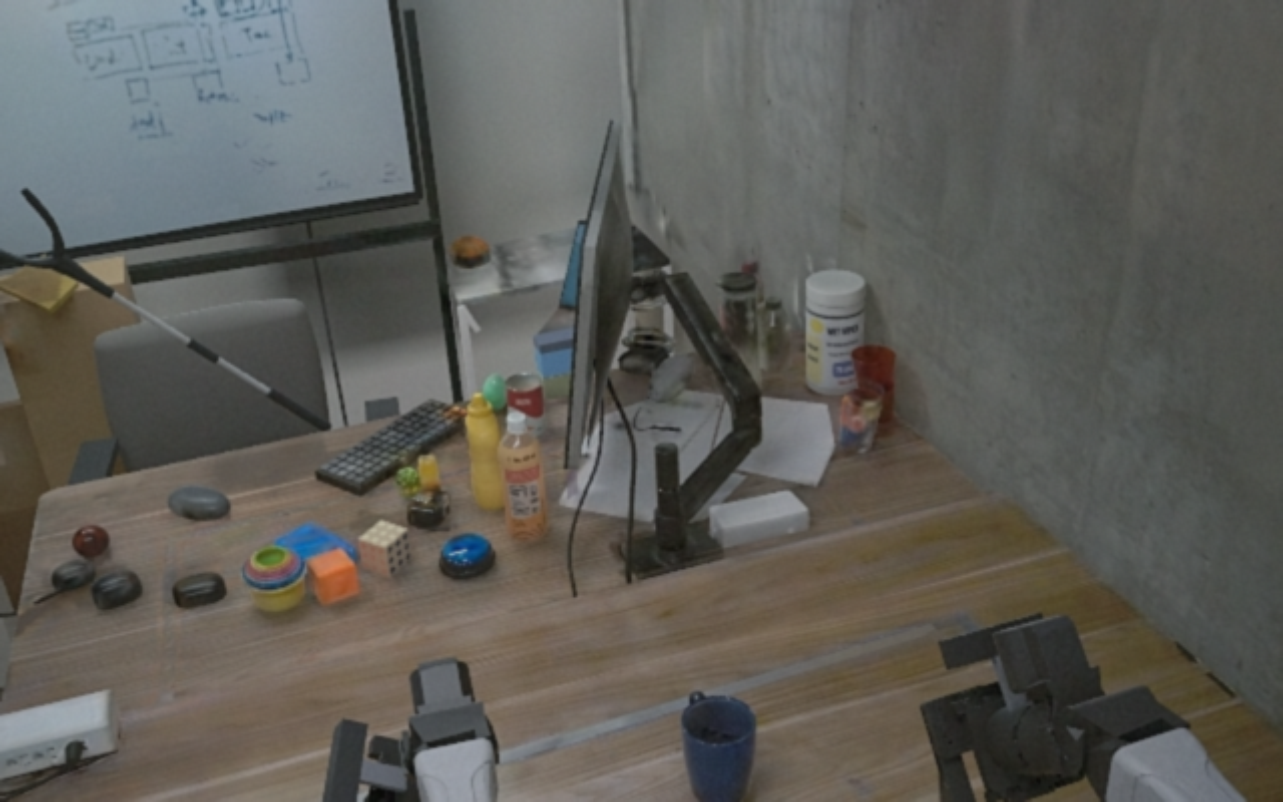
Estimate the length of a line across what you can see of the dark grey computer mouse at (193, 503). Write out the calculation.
Physical span ≈ 10.4 cm
Endpoints: (168, 503), (230, 503)
Apparent span = 230 - 168 = 62 px
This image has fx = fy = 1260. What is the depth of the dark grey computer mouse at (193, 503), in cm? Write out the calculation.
Depth = focal length × physical span / apparent span = 1260 × 10.4 / 62 = 211.4 cm
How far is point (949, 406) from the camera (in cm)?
211.7
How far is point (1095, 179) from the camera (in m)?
1.643
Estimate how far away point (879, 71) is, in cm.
212.8
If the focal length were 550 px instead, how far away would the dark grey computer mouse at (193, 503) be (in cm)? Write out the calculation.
Depth = focal length × physical span / apparent span = 550 × 10.4 / 62 = 92.3 cm
